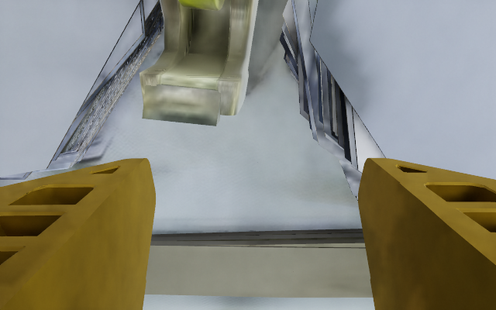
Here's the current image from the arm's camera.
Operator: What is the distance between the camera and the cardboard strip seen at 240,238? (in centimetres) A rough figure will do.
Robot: 34
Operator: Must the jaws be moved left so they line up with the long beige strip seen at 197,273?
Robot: Yes.
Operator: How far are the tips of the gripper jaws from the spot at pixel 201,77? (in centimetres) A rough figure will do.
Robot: 13
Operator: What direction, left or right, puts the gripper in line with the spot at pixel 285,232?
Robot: right
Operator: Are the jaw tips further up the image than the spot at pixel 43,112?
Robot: No.
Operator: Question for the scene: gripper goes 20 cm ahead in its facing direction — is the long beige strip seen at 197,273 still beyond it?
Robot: No.
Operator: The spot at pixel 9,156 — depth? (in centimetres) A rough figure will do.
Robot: 28
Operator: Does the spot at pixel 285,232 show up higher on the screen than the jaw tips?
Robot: No.
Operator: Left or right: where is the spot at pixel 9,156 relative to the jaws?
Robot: left
